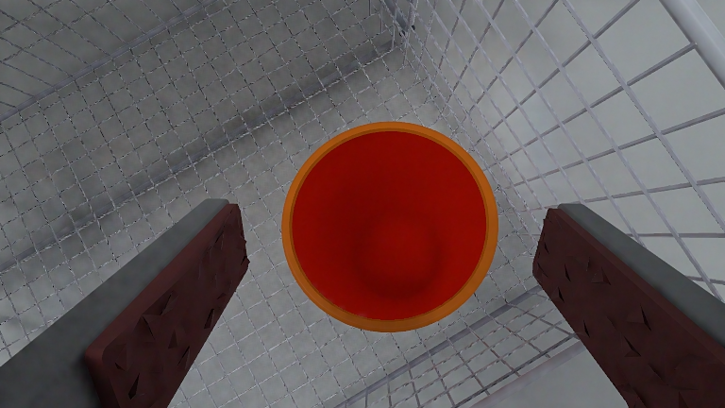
(1) Are the gripper and the orange cup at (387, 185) aligned to within 3.5 centimetres?
Solution: yep
(2) What is the up/down distance the TCP must travel in the tool frame to align with the point at (692, 183) (cm)?
Solution: up 1.1
(3) How much more must the gripper move forward for its fingers to be level with the orange cup (cm)? Leave out the unit.
Solution: 8.9
(4) How far forward of the tool tip is the point at (465, 177), along the tool axis (cm)? Leave out the unit.
Solution: 4.8
(5) Left or right of the gripper: the point at (435, 196)?
Solution: right
(6) Relative to the hand, does the point at (465, 177) fall on the left or right?
Solution: right
(7) Is the point at (692, 183) left or right of the gripper, and by how much (cm)?
Solution: right 6.6
